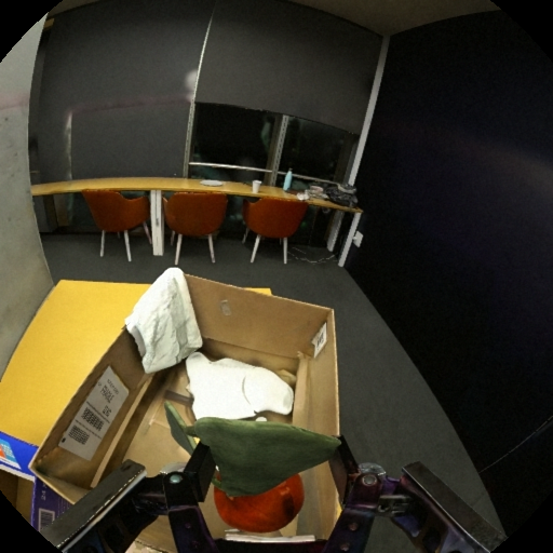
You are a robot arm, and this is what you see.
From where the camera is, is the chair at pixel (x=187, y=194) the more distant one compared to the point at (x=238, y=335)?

yes

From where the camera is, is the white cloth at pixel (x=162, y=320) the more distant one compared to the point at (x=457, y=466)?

no

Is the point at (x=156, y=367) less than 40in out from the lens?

yes

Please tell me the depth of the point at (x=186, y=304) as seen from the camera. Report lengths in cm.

48.9

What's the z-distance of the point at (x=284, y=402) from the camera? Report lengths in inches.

20.7

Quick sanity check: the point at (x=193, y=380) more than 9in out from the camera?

yes

